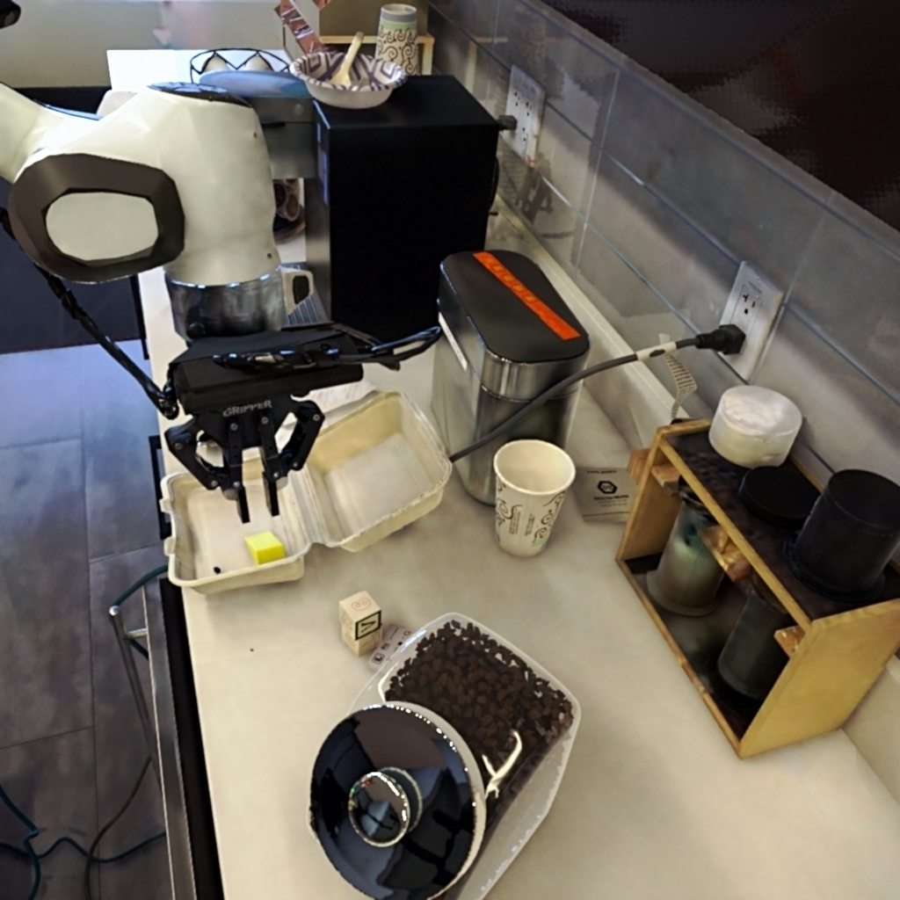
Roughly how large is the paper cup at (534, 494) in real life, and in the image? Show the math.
Physical size ~ 13.1 cm
Opposite edges: (534, 440), (536, 553)
Apparent size = sqrt((536 - 534)**2 + (553 - 440)**2) = 113 px
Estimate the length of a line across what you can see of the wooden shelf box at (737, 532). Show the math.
Physical size ~ 31.8 cm
Opposite edges: (669, 423), (850, 712)
Apparent size = sqrt((850 - 669)**2 + (712 - 423)**2) = 341 px
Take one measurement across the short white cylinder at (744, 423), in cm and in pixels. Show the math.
Physical size ~ 7.6 cm
Opposite edges: (716, 413), (793, 441)
Apparent size = sqrt((793 - 716)**2 + (441 - 413)**2) = 82 px
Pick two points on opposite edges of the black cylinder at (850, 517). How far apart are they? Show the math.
Physical size ~ 11.0 cm
Opposite edges: (822, 596), (868, 471)
Apparent size = sqrt((868 - 822)**2 + (596 - 471)**2) = 133 px
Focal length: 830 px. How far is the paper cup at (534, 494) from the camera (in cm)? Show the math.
Depth = focal length * physical size / apparent size = 830 * 13.1 / 113 = 96.2 cm
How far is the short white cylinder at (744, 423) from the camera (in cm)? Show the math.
Depth = focal length * physical size / apparent size = 830 * 7.6 / 82 = 76.9 cm
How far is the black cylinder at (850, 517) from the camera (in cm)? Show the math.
Depth = focal length * physical size / apparent size = 830 * 11.0 / 133 = 68.6 cm
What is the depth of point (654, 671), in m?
0.856
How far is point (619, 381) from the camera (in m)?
1.130
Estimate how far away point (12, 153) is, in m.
0.632
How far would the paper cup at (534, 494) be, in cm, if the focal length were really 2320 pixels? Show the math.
Depth = focal length * physical size / apparent size = 2320 * 13.1 / 113 = 269.0 cm
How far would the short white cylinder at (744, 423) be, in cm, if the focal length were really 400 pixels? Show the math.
Depth = focal length * physical size / apparent size = 400 * 7.6 / 82 = 37.1 cm
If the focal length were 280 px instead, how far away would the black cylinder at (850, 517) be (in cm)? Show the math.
Depth = focal length * physical size / apparent size = 280 * 11.0 / 133 = 23.2 cm
